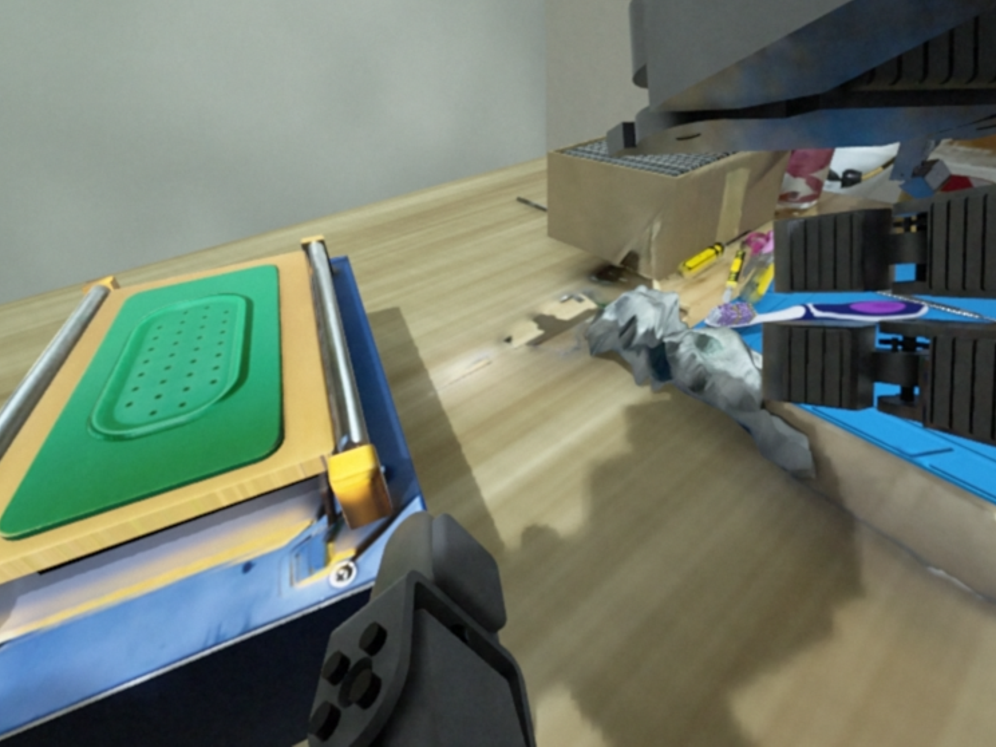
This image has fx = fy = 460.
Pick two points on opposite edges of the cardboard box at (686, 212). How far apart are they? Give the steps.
Real size ≈ 27.9 cm
Edge pixels: (547, 201), (770, 219)
Size in pixels = √((770 − 547)² + (219 − 201)²) = 224 px
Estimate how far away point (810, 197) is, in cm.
58.9
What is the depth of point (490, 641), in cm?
8.3
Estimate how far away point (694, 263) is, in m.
0.456
